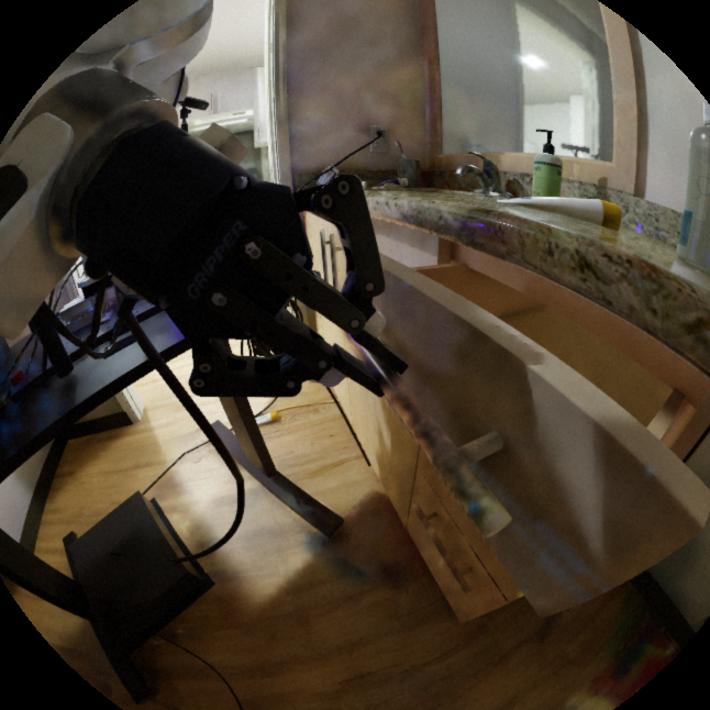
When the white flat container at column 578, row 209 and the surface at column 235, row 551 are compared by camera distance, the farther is the surface at column 235, row 551.
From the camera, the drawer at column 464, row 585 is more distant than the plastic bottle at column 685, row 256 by 221 mm.
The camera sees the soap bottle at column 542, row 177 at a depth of 456 mm.
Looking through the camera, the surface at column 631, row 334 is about 133 mm away.
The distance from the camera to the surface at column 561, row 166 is 427 mm.
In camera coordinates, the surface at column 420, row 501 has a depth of 535 mm.
